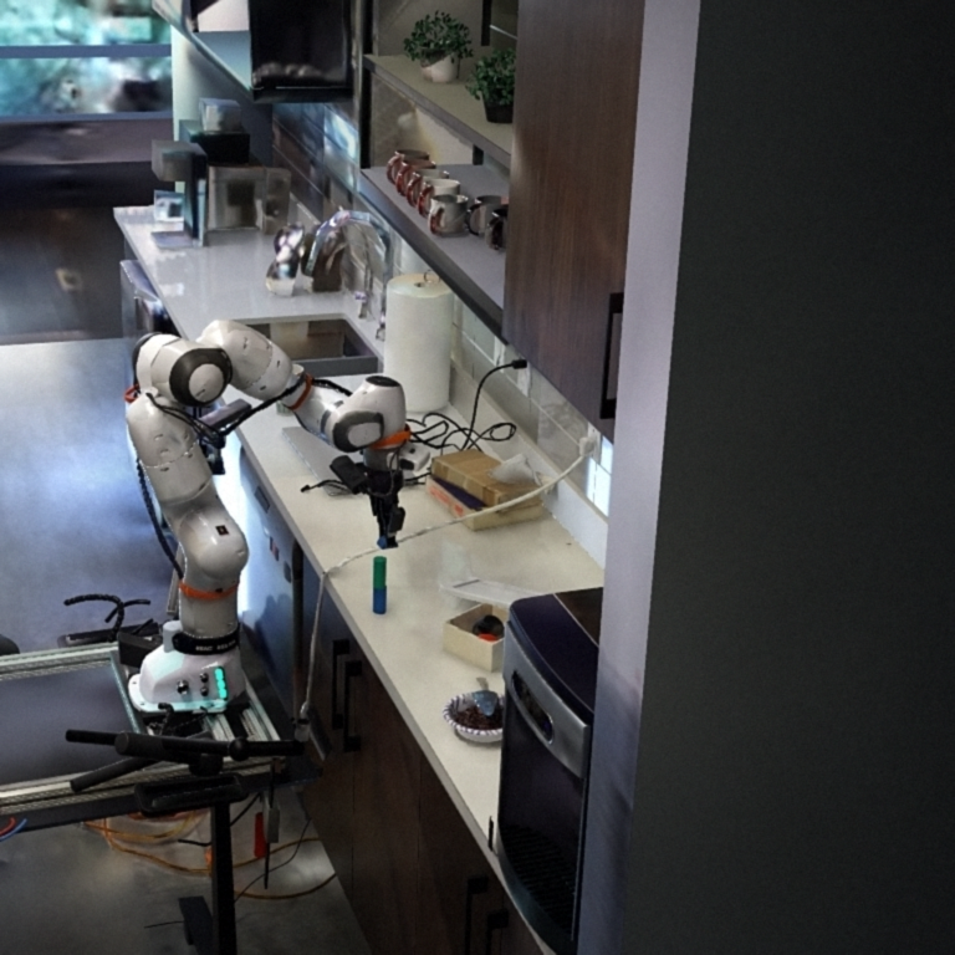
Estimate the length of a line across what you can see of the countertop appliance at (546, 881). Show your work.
Actual size ≈ 10.6 cm
Endpoints: (513, 901), (571, 866)
Apparent size = √((571 - 513)² + (901 - 866)²) = 68 px
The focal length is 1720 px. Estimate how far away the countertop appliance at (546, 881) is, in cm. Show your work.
Distance from the camera = focal length · actual size / apparent size = 1720 · 10.6 / 68 = 268.1 cm
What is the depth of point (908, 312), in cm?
198.1
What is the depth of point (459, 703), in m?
3.187
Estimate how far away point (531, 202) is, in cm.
312.1
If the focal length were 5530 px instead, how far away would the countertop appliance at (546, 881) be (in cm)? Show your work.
Distance from the camera = focal length · actual size / apparent size = 5530 · 10.6 / 68 = 862.0 cm
